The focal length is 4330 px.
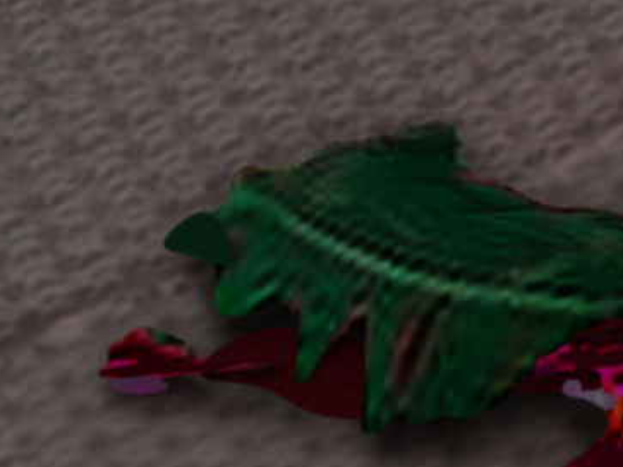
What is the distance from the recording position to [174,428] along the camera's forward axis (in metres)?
0.83

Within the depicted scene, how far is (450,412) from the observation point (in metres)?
0.81

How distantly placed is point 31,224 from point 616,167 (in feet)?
0.38

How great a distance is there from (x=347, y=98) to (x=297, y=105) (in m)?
0.01

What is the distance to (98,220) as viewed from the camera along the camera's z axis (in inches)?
33.73

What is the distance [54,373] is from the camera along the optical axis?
0.84 m

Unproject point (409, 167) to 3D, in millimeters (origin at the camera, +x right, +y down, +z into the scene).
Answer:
(19, -13, 847)

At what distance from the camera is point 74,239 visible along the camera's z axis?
855mm

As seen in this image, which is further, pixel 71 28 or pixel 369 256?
pixel 71 28

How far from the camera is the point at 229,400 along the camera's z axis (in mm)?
833

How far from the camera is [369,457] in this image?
2.704 feet

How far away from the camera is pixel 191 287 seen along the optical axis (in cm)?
84.7

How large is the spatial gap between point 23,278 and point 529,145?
10.4 cm

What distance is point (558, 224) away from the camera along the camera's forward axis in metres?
0.83

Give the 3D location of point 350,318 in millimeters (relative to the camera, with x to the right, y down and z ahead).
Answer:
(7, 16, 822)

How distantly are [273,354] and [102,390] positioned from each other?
0.04 meters

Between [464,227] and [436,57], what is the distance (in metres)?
0.06

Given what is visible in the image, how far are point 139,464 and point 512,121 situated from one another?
10.4cm

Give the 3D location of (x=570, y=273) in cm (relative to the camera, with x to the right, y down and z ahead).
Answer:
(4.9, 0.8, 81.9)

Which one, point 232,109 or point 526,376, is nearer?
point 526,376
